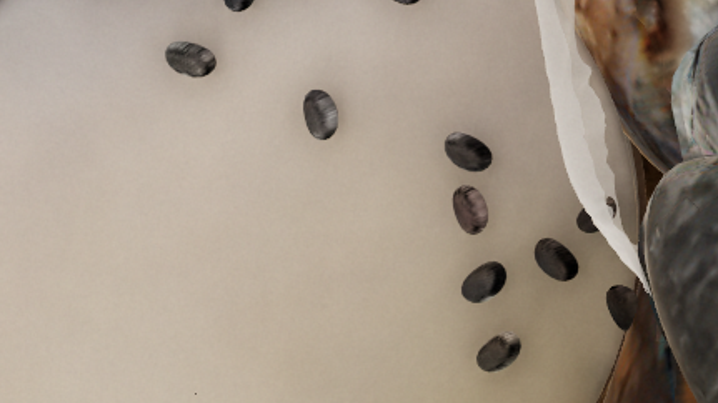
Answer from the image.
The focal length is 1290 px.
Q1. From the camera, how far is pixel (207, 190)?
A1. It's about 275 mm away.

Q2. How far from the camera would you say pixel (710, 169) is?
A2. Maybe 234 mm.

Q3. Looking at this photo, what's the depth of pixel (528, 377)?
A3. Its depth is about 266 mm.

Q4. Work out how far pixel (407, 132) is from the camera's viewpoint.
A4. Roughly 269 mm from the viewpoint.

Q5. What's the depth of pixel (274, 5) in this frame?
A5. It's 272 mm away.

Q6. What's the depth of pixel (267, 2) in this frame?
A6. Roughly 272 mm.

Q7. Give me the range from the camera to pixel (179, 174).
A7. I'd estimate 276 mm.

